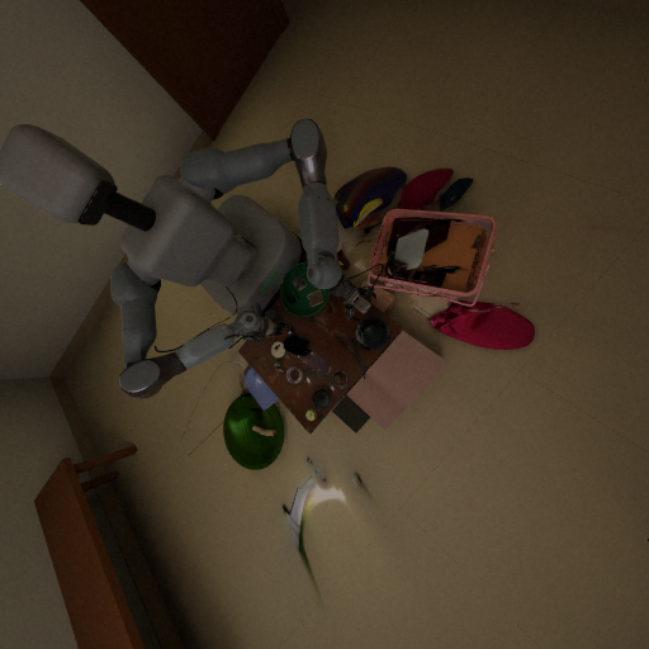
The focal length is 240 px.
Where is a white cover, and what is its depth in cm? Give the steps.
Location: (413, 256)
Opposite edges: (402, 267), (410, 233)
Apparent span = √((410 − 402)² + (267 − 233)²) = 35 px
Real span ≈ 14.2 cm
Depth = focal length × real span / apparent span = 240 × 14.2 / 35 = 97.4 cm
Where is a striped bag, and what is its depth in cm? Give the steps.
Location: (359, 195)
Opposite edges: (358, 176), (382, 211)
Apparent span = √((382 − 358)² + (211 − 176)²) = 42 px
Real span ≈ 23.3 cm
Depth = focal length × real span / apparent span = 240 × 23.3 / 42 = 133.1 cm
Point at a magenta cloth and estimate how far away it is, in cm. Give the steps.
Location: (469, 321)
Opposite edges: (478, 346), (486, 303)
Apparent span = √((486 − 478)² + (346 − 303)²) = 44 px
Real span ≈ 19.6 cm
Depth = focal length × real span / apparent span = 240 × 19.6 / 44 = 106.9 cm
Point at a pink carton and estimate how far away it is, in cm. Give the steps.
Location: (394, 378)
Opposite edges: (367, 413), (425, 347)
Apparent span = √((425 − 367)² + (413 − 347)²) = 88 px
Real span ≈ 37.1 cm
Depth = focal length × real span / apparent span = 240 × 37.1 / 88 = 101.2 cm
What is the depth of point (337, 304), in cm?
113.5
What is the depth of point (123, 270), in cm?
75.6
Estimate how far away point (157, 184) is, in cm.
73.2
